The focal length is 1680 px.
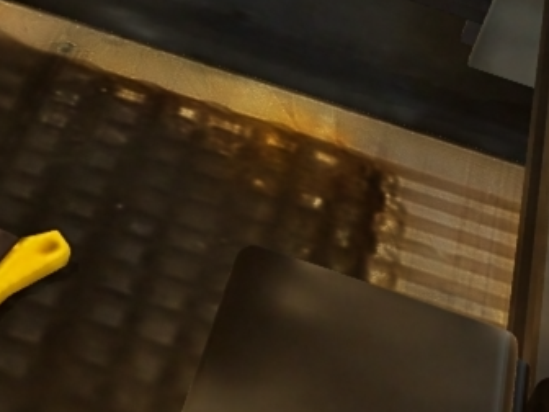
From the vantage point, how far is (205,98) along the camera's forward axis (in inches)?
22.44

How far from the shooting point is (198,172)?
53.5 centimetres

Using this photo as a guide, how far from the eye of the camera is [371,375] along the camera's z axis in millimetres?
245

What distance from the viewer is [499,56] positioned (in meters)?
0.58

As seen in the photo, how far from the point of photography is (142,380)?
451mm

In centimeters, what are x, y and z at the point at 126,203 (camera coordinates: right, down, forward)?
(-4.5, -0.1, 51.1)

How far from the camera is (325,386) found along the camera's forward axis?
24.0 centimetres

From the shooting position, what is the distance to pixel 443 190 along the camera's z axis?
0.57 metres

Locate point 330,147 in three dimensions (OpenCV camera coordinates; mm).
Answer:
(19, -19, 567)

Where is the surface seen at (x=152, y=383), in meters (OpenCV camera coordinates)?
(-0.033, 0.048, 0.451)

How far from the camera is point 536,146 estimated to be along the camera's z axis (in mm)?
396

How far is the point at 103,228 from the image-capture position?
0.50m
